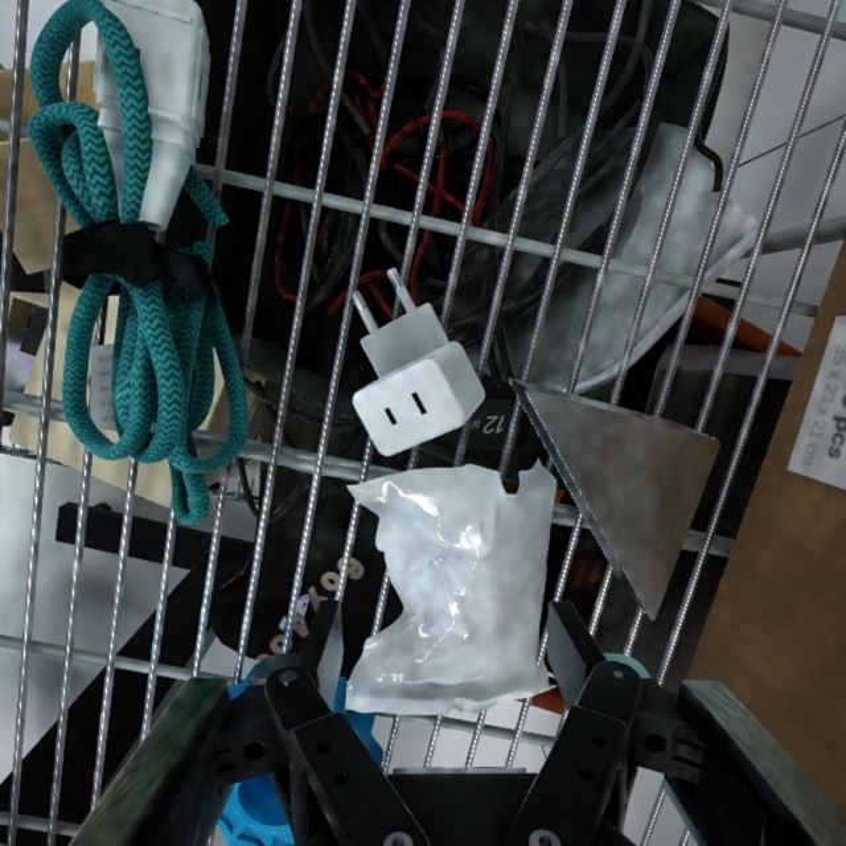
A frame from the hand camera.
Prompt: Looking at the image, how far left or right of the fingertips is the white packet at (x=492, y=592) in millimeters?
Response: Right by 19mm

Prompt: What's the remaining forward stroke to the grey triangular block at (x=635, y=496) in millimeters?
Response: Approx. 13mm

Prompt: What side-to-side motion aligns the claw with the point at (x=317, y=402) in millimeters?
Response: Left by 70mm

